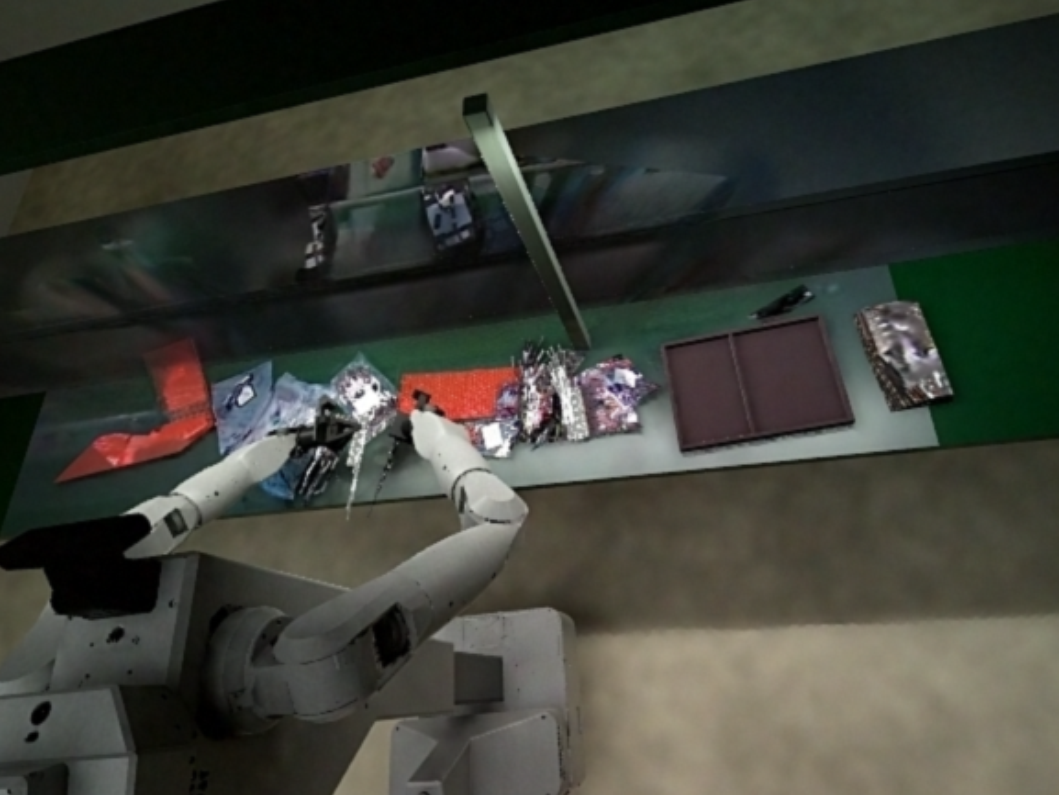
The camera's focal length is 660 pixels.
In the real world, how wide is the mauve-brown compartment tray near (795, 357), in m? roughly 0.40 meters
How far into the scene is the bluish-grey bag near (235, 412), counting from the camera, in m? roughly 1.94 meters
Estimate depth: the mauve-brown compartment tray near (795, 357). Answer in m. roughly 1.61 meters
